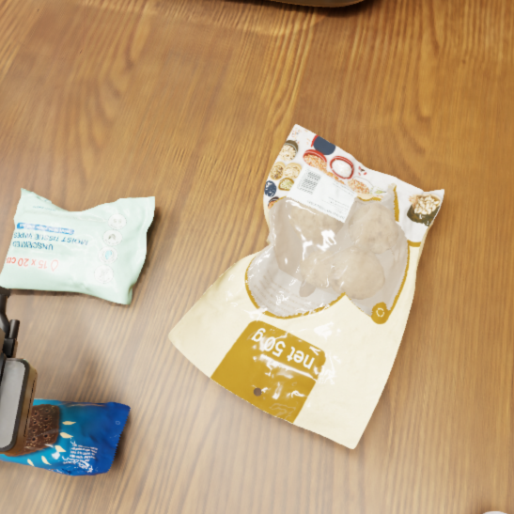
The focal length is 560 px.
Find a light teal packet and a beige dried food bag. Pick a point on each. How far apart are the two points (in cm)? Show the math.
Light teal packet: pixel (85, 251), depth ≈ 43.1 cm
Beige dried food bag: pixel (329, 351), depth ≈ 39.3 cm
Gap in the image plane ≈ 19.7 cm
Depth gap = 43.1 − 39.3 = 3.8 cm
Distance = √(gap in the image plane² + depth gap²) = √(19.7² + 3.8²) = 20.1 cm
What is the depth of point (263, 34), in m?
0.550
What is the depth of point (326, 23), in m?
0.553
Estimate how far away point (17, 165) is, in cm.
49.8
